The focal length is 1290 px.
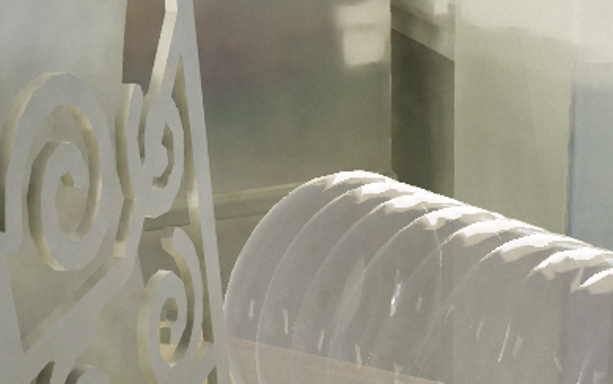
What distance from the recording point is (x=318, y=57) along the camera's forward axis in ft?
2.10

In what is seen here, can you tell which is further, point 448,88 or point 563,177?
point 448,88

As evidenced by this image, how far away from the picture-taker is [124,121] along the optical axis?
21.4 cm

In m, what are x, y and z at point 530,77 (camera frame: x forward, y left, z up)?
(0.539, -0.093, 0.047)

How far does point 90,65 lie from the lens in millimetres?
231

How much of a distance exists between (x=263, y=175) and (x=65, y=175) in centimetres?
45.5

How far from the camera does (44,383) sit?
19.2 centimetres

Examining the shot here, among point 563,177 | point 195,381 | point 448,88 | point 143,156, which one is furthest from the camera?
point 448,88

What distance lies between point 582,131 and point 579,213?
0.04 metres

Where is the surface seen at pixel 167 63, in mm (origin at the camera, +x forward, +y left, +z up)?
(229, 25, 23)

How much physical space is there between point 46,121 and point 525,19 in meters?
0.35

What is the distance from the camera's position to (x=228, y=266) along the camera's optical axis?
0.66 metres

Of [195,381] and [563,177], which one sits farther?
[563,177]

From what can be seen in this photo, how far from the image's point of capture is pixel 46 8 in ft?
0.68

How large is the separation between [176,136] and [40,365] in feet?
0.20

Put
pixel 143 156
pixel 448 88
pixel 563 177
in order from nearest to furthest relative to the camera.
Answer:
1. pixel 143 156
2. pixel 563 177
3. pixel 448 88

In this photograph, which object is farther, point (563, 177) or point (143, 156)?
point (563, 177)

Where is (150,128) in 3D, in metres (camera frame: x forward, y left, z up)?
(0.223, 0.027, 0.011)

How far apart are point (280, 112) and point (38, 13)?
0.44 meters

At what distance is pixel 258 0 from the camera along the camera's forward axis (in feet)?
2.03

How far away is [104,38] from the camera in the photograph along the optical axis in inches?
9.23

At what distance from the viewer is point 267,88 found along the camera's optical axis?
2.087 ft

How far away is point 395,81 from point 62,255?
0.56m
